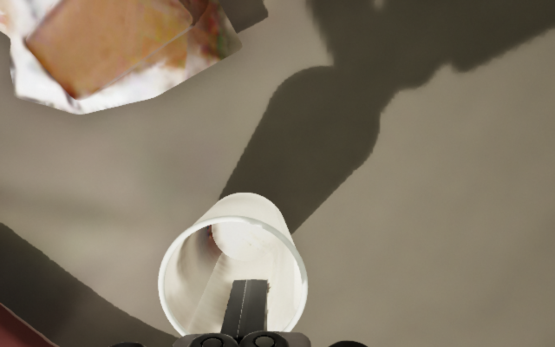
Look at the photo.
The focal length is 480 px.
(1) Answer this for the image: point (235, 251) closer to the camera than point (204, 68)?
Solution: Nope
(2) If I'm looking through this camera, how far away is point (46, 27)?
Solution: That's 182 mm.
(3) From point (225, 288), how far is point (224, 54)?
Solution: Best guess: 100 mm.
(4) Looking at this photo, what's the depth of point (196, 19)?
Solution: It's about 188 mm away.
(5) What's the distance from my viewpoint to point (225, 288)?
Solution: I'd say 208 mm.
(6) depth of point (149, 14)
Solution: About 181 mm.
(7) How far do you reckon point (196, 19) is from point (46, 27)?
Solution: Straight line: 57 mm.
(8) Looking at this photo, what's the depth of point (224, 54)?
Solution: Estimated at 194 mm.
